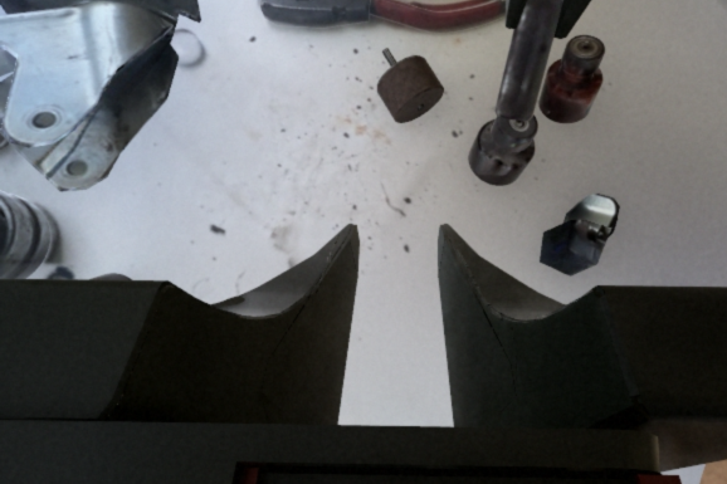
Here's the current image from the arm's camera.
Input: How do the red handled pliers at (349, 6) and the dark grey pin at (536, 30) compare, which is closer to the camera?
Output: Looks like the dark grey pin.
Input: What width must the gripper clear to close on the red-brown stepped cylinder at (569, 101)?
Output: The red-brown stepped cylinder at (569, 101): about 3.4 centimeters.
Input: So how far is the brown cylinder at (403, 78) from the red-brown stepped cylinder at (569, 101)?
Output: I get 10.5 centimeters.
Input: Estimate how far from the lens the angular metallic fitting at (571, 245) is.
Output: It's 25.2 centimeters away.
Input: For this image, determine the depth of the red-brown stepped cylinder at (569, 101).
Output: Its depth is about 27.1 centimeters.
Input: Distance of the brown cylinder at (403, 78) from the lens?
Output: Looks like 26.0 centimeters.
